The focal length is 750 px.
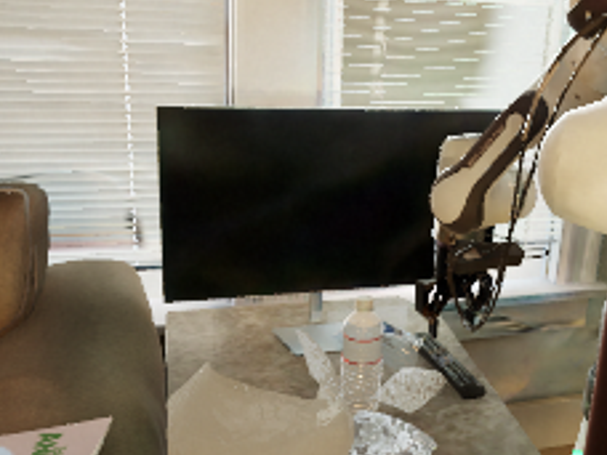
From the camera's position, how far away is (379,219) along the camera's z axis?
1388 mm

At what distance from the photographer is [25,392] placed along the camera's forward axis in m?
1.030

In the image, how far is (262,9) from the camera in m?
1.498

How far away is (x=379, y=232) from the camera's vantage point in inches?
55.09

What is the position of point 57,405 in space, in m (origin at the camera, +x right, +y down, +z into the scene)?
(-0.287, 0.213, 0.991)

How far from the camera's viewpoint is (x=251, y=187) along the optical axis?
4.332 feet

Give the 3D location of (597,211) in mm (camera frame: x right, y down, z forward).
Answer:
(235, -12, 575)

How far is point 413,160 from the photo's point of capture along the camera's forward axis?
1.353 metres

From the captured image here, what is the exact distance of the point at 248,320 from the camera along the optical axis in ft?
5.055

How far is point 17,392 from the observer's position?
40.65 inches
